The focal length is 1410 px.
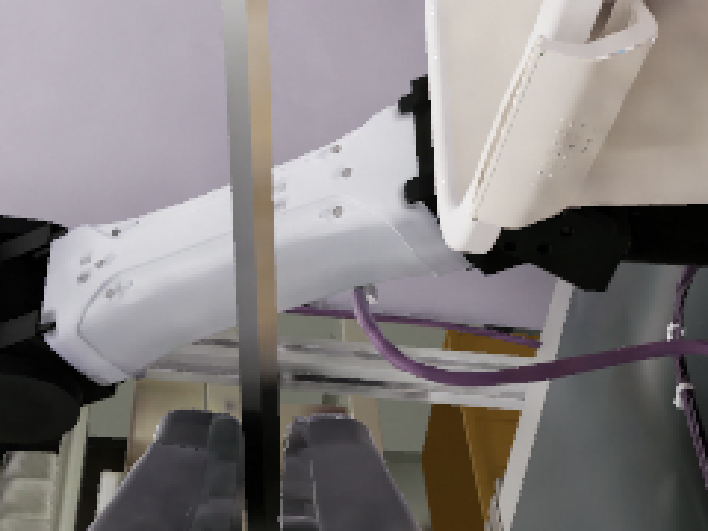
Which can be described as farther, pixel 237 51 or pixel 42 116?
pixel 42 116

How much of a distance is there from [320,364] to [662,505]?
0.343 meters

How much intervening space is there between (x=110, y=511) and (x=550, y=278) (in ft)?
2.991

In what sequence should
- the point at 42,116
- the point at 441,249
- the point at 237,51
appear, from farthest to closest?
the point at 42,116 → the point at 441,249 → the point at 237,51

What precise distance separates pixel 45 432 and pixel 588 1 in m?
0.413

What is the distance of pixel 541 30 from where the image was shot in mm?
370

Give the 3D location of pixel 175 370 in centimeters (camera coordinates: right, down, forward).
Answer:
(-13.4, 7.9, 106.0)

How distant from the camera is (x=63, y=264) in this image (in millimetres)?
654

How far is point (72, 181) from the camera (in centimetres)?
95.5

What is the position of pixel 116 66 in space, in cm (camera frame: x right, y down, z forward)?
(-15.4, -12.9, 90.0)

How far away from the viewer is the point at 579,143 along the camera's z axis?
383 millimetres

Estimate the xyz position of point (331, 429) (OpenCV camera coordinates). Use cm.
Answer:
(-0.2, 1.6, 13.7)

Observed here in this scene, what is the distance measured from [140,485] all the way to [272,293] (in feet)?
0.074

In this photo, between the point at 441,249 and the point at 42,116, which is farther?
the point at 42,116

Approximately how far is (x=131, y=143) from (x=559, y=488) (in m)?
0.375

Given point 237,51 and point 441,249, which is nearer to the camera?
point 237,51

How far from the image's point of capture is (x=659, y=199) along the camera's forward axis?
0.472m

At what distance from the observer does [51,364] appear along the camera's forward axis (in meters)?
0.649

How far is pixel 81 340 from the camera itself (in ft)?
2.091

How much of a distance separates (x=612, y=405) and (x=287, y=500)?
2.547 feet

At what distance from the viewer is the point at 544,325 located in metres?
1.039

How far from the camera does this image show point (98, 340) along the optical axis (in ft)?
2.102

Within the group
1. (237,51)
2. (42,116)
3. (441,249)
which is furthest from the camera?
(42,116)
